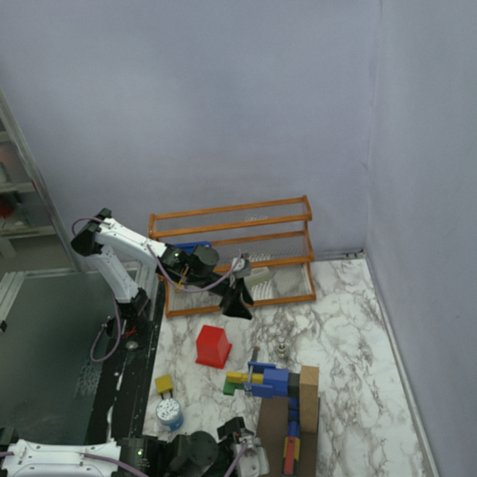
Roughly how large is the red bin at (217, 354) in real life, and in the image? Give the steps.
Physical size ≈ 12.2 cm
Edges: (208, 366), (217, 327)
Apparent size = √((217 − 208)² + (366 − 327)²) = 40 px
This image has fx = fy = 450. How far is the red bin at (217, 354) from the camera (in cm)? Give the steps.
Depth = focal length × physical size / apparent size = 450 × 12.2 / 40 = 137.2 cm
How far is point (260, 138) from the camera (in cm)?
132.9
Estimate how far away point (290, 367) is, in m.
1.296
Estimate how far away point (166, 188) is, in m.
1.452
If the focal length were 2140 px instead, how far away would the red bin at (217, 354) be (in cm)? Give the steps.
Depth = focal length × physical size / apparent size = 2140 × 12.2 / 40 = 652.7 cm
